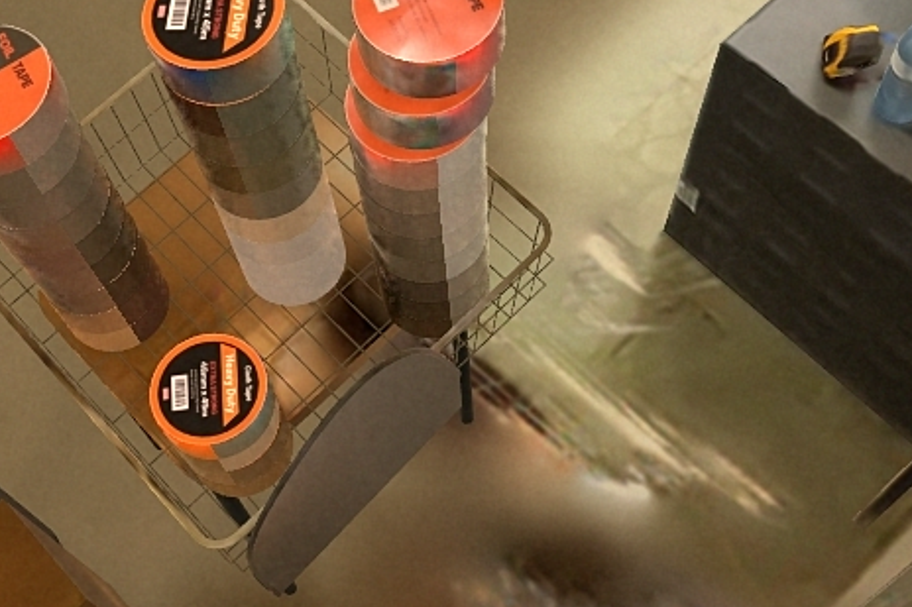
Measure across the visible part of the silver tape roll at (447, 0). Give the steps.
Physical size ≈ 12.6 cm
Edges: (351, 17), (504, 17)
Apparent size = 504 - 351 = 153 px
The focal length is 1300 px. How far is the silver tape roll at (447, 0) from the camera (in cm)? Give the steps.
Distance = focal length × physical size / apparent size = 1300 × 12.6 / 153 = 107.1 cm
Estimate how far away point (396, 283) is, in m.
1.392
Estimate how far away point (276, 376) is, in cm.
150.8
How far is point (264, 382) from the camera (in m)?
1.302
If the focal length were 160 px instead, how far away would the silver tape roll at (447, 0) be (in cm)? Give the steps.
Distance = focal length × physical size / apparent size = 160 × 12.6 / 153 = 13.2 cm
